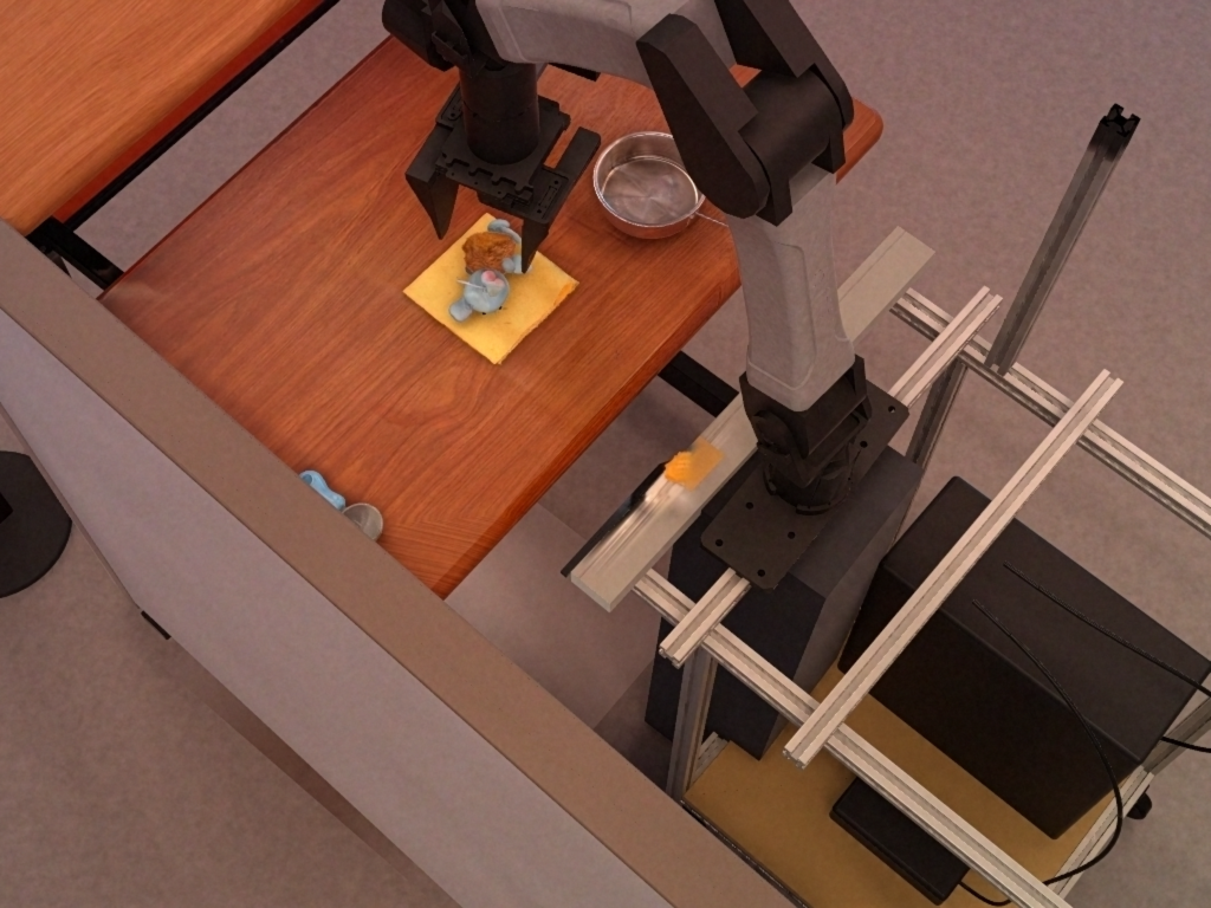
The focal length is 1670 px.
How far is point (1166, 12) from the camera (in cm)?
235.1
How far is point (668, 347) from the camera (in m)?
1.380
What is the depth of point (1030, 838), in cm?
168.3
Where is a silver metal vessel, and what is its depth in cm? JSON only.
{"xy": [654, 181], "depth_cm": 144.6}
